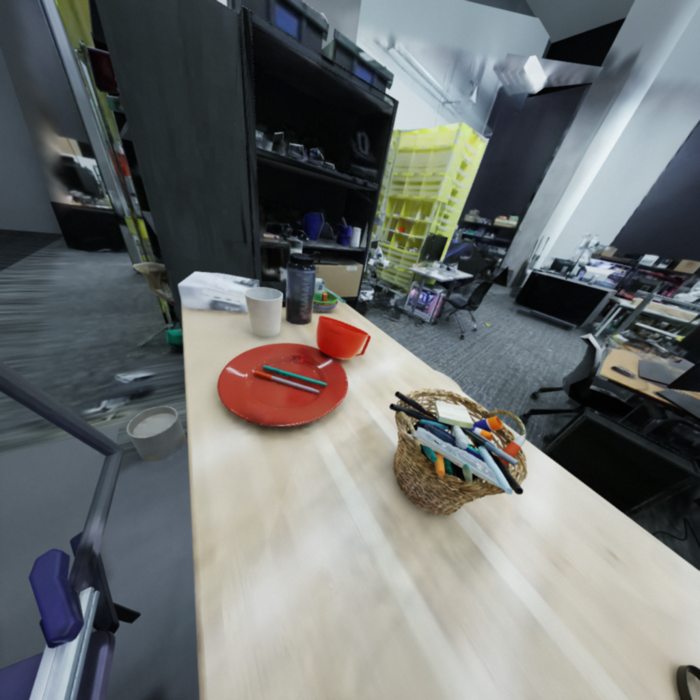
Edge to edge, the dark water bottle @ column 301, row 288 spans 8.6 centimeters.
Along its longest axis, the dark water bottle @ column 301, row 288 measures 18.7 centimeters.
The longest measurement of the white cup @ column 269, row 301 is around 14.8 centimeters.
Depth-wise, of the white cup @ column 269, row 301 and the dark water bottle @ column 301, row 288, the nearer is the white cup.
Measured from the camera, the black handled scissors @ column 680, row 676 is 22.7 centimeters away.
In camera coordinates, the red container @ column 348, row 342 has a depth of 52.9 centimeters.
